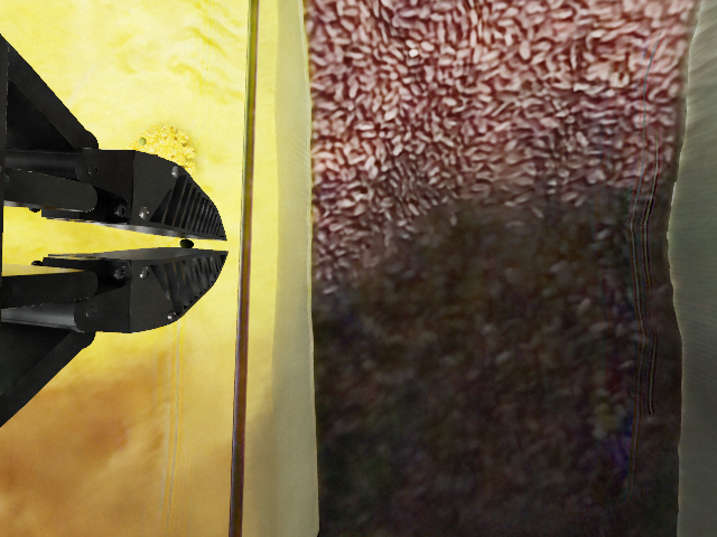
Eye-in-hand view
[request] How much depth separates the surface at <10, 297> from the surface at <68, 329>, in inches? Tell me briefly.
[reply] Close to 0.8 inches.
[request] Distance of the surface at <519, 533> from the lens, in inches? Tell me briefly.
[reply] Its depth is about 13.4 inches.
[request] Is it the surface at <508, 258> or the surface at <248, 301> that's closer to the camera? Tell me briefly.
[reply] The surface at <248, 301>, by the look of it.
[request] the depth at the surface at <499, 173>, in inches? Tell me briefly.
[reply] The surface at <499, 173> sits about 13.9 inches away.
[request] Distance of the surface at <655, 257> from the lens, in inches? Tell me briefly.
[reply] Roughly 12.8 inches.
